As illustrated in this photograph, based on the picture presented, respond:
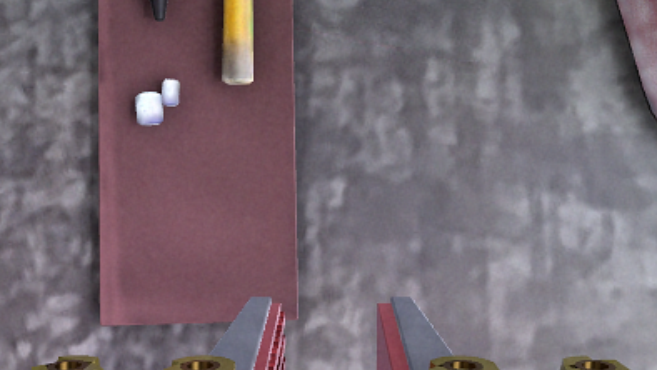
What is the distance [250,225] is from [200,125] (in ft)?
0.13

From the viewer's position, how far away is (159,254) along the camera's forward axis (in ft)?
1.04

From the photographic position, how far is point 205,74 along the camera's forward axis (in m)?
0.32

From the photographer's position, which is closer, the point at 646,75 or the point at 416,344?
the point at 416,344

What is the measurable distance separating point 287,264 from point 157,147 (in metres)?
0.06

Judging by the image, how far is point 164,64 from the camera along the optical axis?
0.32 metres

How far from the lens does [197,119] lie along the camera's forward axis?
32.1 cm

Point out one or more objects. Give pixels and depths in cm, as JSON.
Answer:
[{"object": "small white block", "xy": [144, 110], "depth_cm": 31.5}]

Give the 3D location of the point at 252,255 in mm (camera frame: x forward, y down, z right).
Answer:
(316, 24, -26)

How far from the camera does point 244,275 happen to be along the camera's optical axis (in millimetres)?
316

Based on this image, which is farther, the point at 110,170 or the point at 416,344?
the point at 110,170

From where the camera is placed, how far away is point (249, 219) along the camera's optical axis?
12.49 inches

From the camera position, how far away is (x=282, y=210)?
31.7cm

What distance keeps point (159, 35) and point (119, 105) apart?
0.093ft

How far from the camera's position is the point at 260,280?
31.5 centimetres

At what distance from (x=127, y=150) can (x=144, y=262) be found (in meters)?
0.04

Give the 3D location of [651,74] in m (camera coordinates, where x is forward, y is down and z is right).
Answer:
(0.318, -0.038, 0.111)

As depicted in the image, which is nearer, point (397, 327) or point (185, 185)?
point (397, 327)
